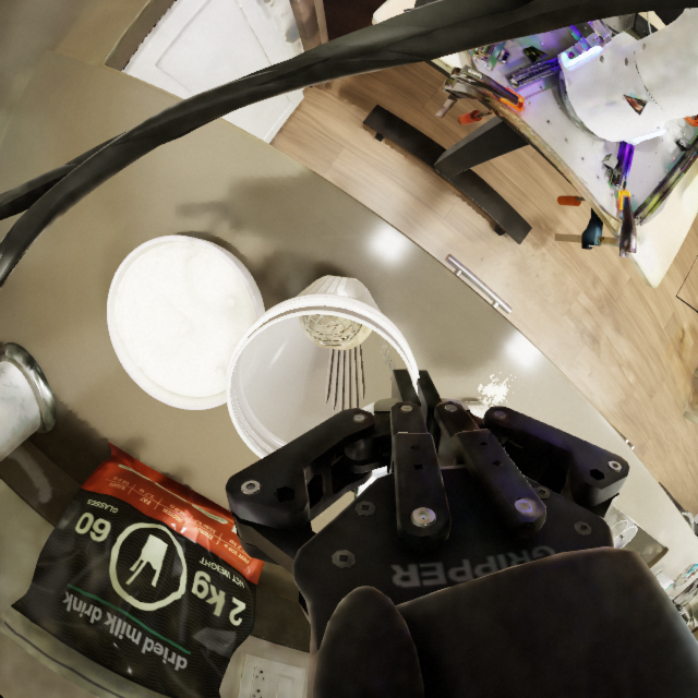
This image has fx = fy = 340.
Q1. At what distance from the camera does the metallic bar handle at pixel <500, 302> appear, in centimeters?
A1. Roughly 45.5 cm from the viewpoint.

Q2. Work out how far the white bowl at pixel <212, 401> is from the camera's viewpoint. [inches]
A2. Depth: 12.0 in.

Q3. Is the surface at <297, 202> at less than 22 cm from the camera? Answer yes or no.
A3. no

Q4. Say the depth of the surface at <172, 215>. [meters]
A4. About 0.306 m from the camera.

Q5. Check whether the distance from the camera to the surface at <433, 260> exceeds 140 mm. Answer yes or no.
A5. yes

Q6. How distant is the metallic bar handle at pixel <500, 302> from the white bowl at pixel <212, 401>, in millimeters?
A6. Somewhere around 398 mm.

